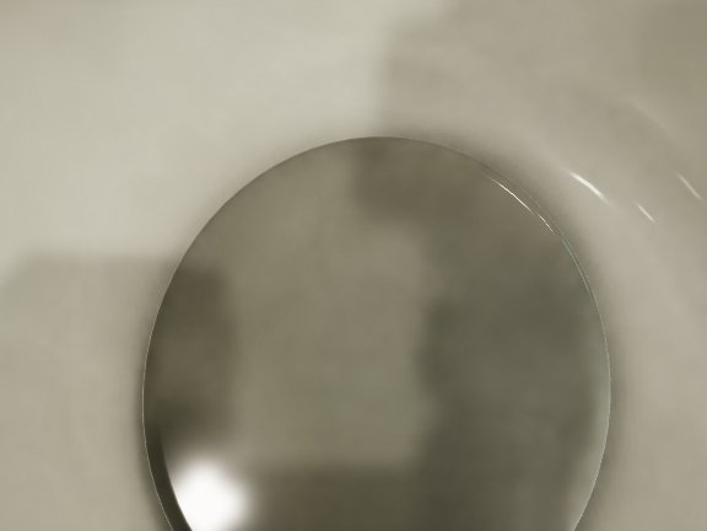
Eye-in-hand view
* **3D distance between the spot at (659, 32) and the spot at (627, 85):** 1.1 cm
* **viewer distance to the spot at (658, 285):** 14.4 cm
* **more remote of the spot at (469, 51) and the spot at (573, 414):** The spot at (469, 51)
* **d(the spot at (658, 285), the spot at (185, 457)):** 7.9 cm
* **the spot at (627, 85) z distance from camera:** 15.3 cm
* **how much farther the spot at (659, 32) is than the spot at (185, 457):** 2.1 cm
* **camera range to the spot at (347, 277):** 13.4 cm
